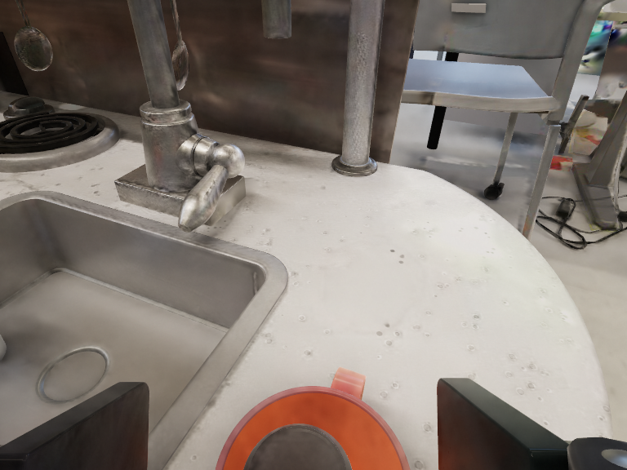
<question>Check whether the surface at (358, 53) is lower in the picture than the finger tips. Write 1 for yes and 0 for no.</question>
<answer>0</answer>
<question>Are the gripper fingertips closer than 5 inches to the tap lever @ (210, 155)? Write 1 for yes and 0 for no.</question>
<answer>0</answer>
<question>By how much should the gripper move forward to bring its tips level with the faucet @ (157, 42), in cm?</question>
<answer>approximately 12.5 centimetres</answer>
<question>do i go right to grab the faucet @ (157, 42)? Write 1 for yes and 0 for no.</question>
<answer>0</answer>
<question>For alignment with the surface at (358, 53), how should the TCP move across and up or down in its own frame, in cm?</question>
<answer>3.9 centimetres to the right / 20.5 centimetres up</answer>
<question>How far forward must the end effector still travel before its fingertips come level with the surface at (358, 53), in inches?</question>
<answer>approximately 7.0 inches</answer>
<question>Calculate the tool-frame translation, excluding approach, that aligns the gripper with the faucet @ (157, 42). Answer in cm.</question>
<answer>9.3 centimetres to the left / 18.0 centimetres up</answer>
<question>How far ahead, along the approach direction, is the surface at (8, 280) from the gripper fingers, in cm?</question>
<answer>approximately 20.5 centimetres</answer>
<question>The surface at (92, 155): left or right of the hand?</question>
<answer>left</answer>
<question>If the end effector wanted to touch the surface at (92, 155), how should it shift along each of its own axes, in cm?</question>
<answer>21.2 centimetres to the left / 15.2 centimetres up / 26.1 centimetres forward</answer>
